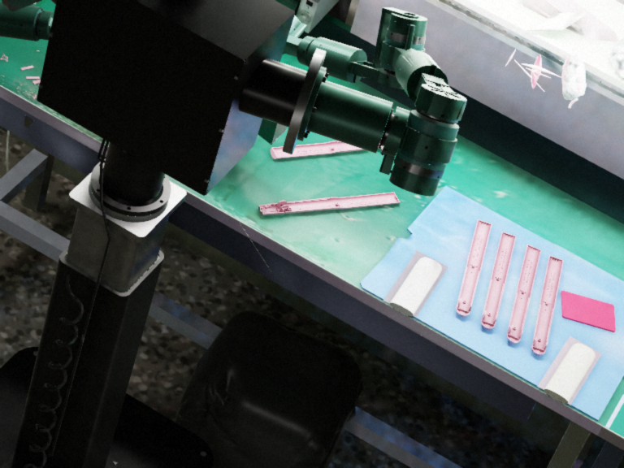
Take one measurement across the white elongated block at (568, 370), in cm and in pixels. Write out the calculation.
Actual size ≈ 6.7 cm
Edges: (553, 361), (585, 380)
Size in the image = √((585 − 553)² + (380 − 361)²) = 37 px
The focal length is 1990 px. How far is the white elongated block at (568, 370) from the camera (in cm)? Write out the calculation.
Distance = focal length × actual size / size in the image = 1990 × 6.7 / 37 = 360.4 cm
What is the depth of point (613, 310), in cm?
373.4
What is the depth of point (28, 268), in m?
4.715
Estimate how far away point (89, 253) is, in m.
3.352
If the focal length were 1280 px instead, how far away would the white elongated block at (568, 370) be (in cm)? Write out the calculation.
Distance = focal length × actual size / size in the image = 1280 × 6.7 / 37 = 231.8 cm
